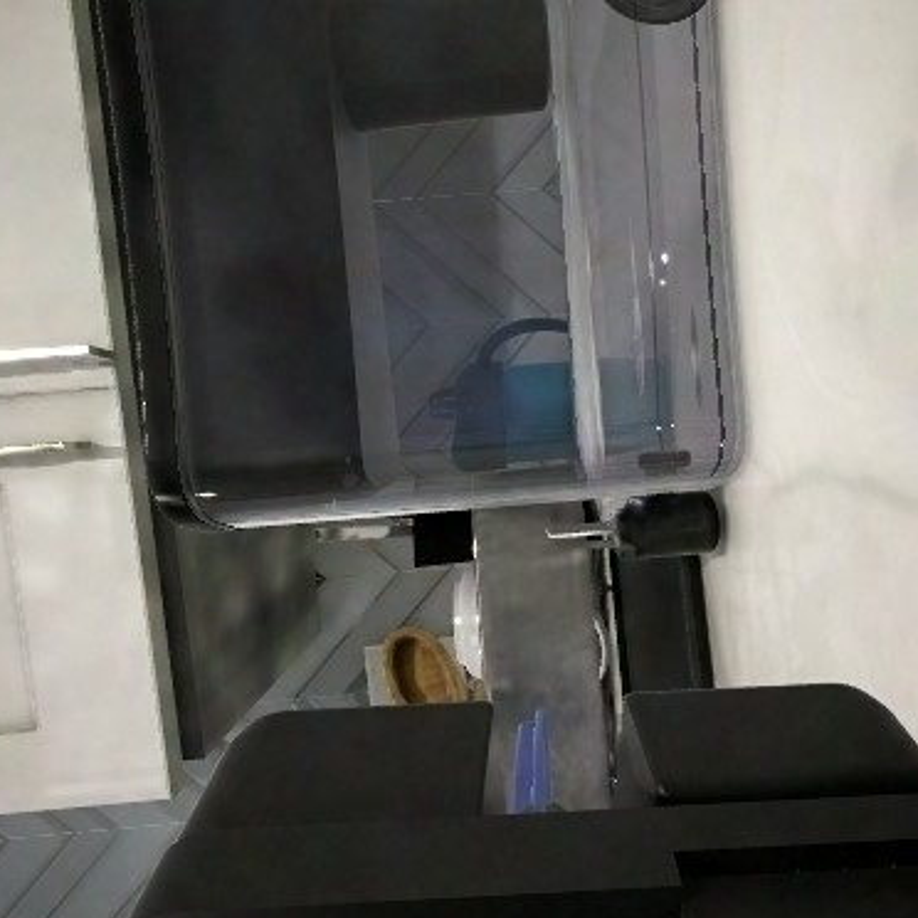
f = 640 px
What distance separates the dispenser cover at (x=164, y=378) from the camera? 27.1 centimeters
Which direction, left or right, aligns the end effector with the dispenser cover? Left
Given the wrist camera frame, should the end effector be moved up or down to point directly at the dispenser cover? Up
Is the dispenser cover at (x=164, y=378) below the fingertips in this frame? No
